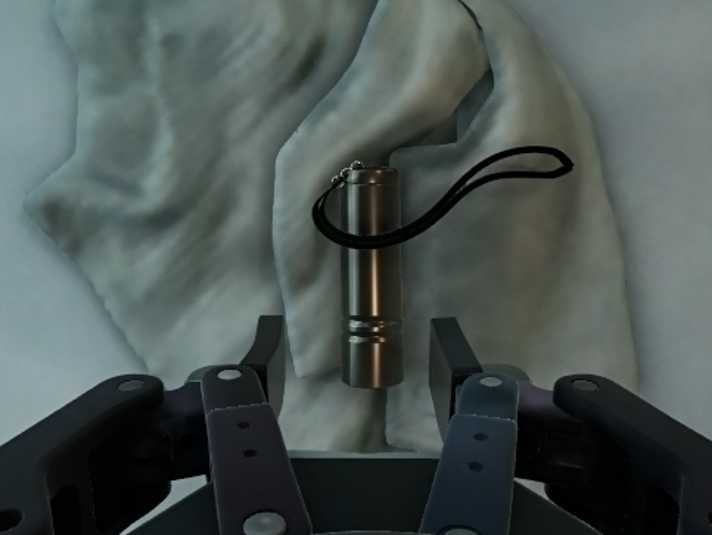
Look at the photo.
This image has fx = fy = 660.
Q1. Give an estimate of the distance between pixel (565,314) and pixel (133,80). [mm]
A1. 223 mm

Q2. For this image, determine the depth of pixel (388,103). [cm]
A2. 27.6 cm

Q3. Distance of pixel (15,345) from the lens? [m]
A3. 0.312 m

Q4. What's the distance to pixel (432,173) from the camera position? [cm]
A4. 28.6 cm

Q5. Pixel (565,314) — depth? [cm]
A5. 30.0 cm

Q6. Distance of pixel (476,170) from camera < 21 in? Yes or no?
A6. Yes

